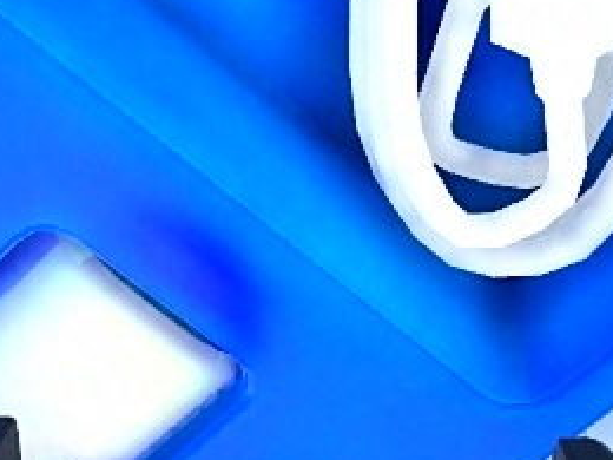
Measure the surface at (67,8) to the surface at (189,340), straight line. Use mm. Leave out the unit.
32

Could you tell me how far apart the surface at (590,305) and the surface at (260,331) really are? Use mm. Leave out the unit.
32

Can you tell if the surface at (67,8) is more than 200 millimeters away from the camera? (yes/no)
No

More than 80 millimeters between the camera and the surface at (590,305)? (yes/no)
Yes

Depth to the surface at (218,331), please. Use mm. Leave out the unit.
152

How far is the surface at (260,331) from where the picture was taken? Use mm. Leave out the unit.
152

